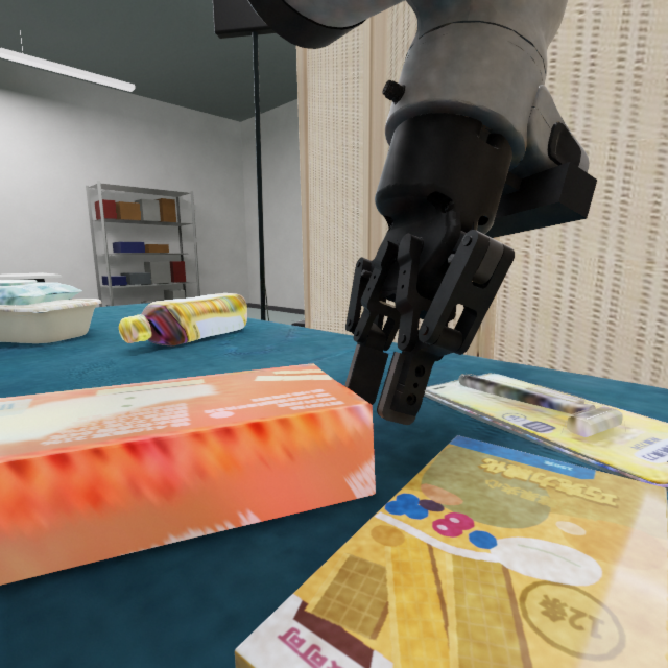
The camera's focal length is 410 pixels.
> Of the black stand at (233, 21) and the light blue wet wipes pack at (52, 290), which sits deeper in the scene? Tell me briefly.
Probably the black stand.
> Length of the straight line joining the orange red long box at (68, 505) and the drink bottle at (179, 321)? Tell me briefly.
Close to 42.2cm.
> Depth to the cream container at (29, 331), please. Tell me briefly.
Roughly 58.8cm.
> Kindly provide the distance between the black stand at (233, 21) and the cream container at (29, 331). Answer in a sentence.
I'd say 120.8cm.
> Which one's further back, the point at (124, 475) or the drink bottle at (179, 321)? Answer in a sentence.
That would be the drink bottle at (179, 321).
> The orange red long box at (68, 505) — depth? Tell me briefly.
Around 16.1cm.
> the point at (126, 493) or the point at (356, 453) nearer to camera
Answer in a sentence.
It's the point at (126, 493).
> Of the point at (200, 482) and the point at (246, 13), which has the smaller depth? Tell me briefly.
The point at (200, 482), it seems.
